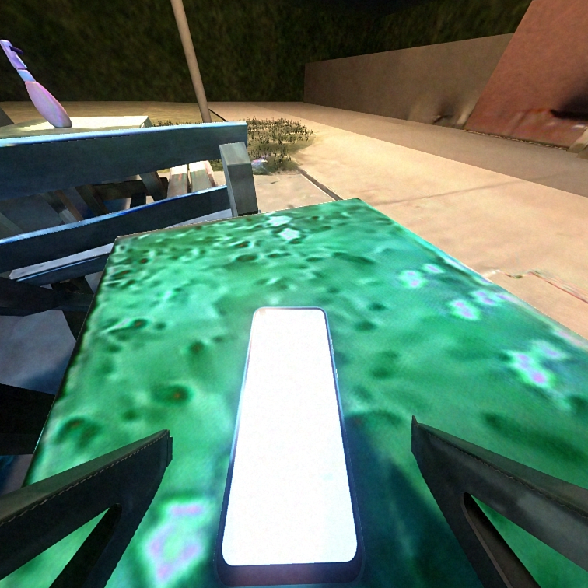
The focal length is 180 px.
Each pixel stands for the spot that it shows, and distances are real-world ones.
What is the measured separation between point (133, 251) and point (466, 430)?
42.1 centimetres

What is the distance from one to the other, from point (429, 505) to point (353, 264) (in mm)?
224

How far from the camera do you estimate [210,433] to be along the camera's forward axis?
0.13 m

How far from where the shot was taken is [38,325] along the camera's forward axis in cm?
83.6

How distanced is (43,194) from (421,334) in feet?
4.78

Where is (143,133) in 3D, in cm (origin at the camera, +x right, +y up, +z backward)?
(-24.1, 25.8, -28.5)

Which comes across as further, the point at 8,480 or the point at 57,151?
the point at 8,480

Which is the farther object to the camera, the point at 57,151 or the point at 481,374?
the point at 57,151

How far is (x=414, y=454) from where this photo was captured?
0.07 meters

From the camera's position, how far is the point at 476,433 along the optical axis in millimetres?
130

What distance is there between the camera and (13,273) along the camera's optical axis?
539 mm

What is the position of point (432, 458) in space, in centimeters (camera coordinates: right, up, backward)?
(4.6, -5.4, -5.8)

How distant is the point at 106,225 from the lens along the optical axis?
40.5 cm

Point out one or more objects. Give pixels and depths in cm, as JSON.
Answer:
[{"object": "mobile phone", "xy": [299, 467], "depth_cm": 11.1}, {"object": "pink bottle", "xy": [43, 99], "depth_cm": 68.6}]

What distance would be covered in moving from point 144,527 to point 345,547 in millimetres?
112

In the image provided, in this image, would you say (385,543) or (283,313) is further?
(283,313)

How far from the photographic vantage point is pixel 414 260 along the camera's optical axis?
259 millimetres

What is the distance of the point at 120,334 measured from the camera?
178 millimetres
